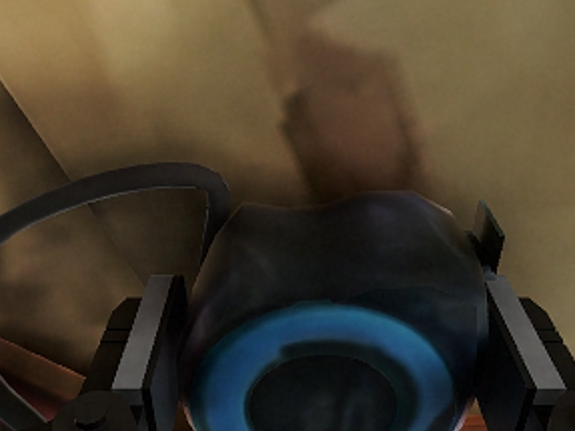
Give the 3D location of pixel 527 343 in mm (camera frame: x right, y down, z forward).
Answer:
(45, 24, 109)

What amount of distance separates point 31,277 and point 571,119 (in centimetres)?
14.6

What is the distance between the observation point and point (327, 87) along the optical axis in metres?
0.127

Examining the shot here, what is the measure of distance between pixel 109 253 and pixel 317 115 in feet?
0.244

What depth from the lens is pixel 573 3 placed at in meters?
0.119

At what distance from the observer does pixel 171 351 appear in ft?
0.386

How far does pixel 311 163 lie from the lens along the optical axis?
5.33 inches

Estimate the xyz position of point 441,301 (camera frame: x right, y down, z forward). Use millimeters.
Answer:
(28, 16, 107)

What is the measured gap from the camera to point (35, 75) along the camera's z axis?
126 millimetres

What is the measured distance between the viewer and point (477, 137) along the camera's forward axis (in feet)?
0.435

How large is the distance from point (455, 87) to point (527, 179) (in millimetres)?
29

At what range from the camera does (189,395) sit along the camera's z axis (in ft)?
0.392

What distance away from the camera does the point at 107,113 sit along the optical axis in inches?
5.10

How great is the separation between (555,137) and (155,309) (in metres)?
0.094

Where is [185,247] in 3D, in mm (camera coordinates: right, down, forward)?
(-25, 8, 146)

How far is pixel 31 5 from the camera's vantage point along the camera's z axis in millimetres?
119
